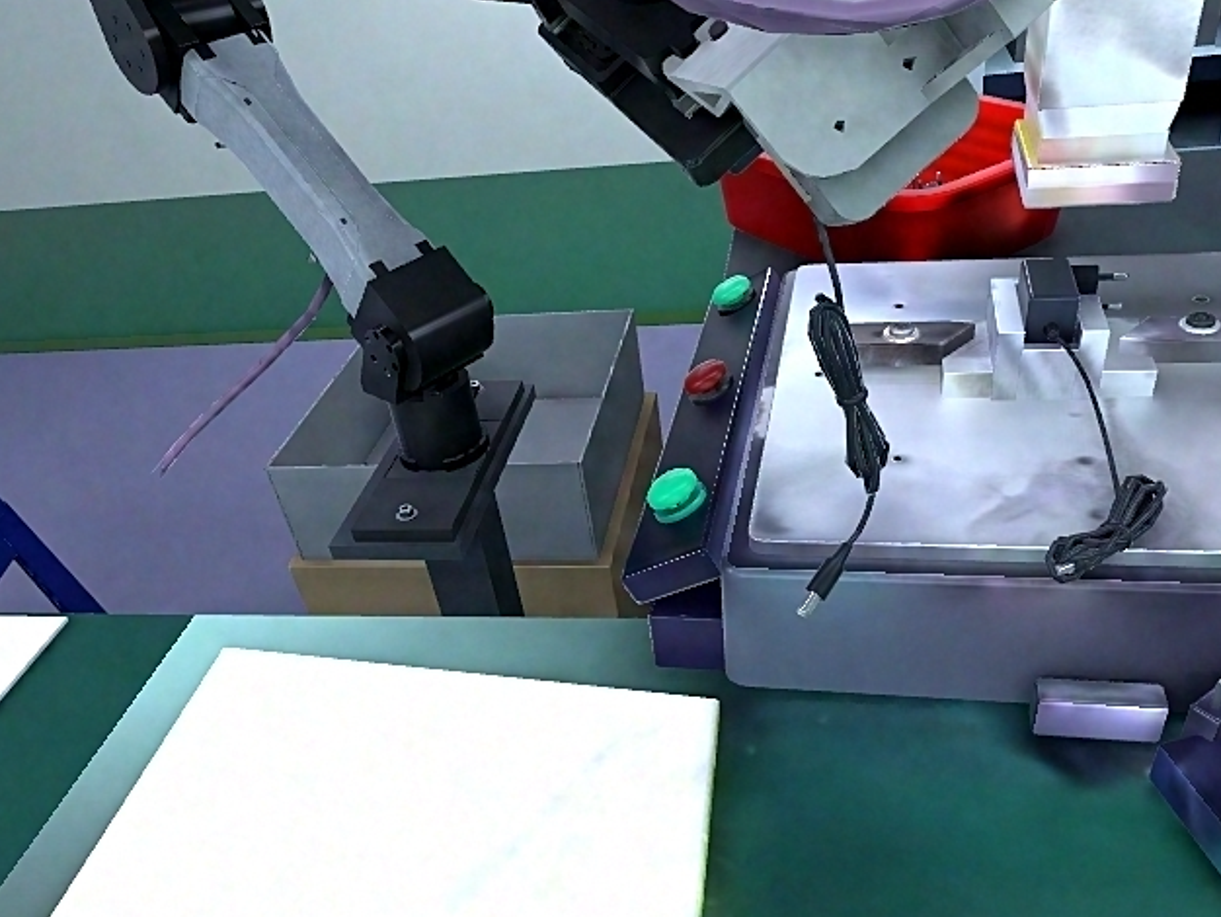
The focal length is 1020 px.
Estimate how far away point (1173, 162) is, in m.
0.49
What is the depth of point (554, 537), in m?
1.15
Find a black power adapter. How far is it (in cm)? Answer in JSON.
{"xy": [1048, 320], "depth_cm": 56.5}
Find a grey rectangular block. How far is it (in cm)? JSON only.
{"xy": [1106, 713], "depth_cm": 49.3}
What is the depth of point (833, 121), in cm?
23.3
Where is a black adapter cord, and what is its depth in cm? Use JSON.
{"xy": [1087, 545], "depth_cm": 46.1}
